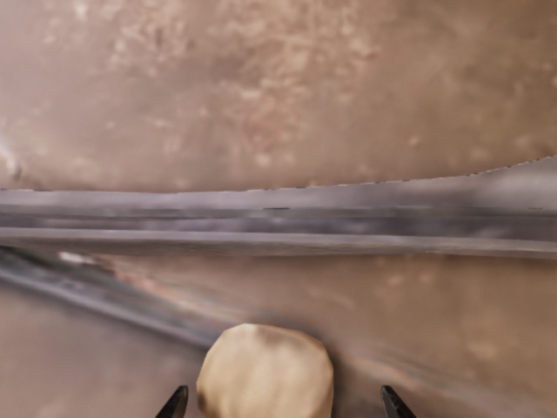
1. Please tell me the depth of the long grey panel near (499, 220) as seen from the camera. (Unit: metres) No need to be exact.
0.12 metres.
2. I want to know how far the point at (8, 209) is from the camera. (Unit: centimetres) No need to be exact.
12 centimetres.
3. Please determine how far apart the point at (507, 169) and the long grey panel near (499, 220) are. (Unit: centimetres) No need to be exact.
2 centimetres.
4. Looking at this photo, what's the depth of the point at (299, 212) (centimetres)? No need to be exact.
12 centimetres.
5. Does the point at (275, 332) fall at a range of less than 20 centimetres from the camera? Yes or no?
Yes.
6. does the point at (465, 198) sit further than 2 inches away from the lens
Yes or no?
Yes.
